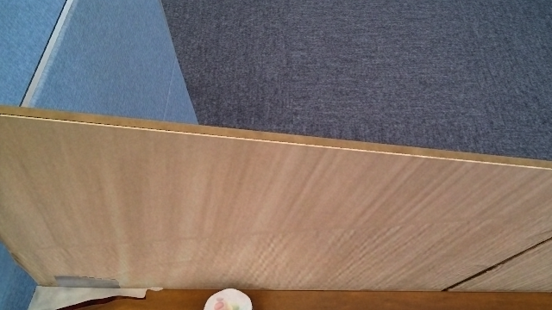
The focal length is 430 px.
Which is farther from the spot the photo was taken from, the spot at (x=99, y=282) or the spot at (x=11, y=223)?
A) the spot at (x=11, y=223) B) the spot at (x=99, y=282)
B)
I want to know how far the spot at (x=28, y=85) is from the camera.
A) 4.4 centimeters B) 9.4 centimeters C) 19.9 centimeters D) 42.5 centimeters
D)
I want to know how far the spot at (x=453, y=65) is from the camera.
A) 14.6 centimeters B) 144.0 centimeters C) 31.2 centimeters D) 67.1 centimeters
B)
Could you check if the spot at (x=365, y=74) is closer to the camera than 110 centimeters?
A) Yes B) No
B)
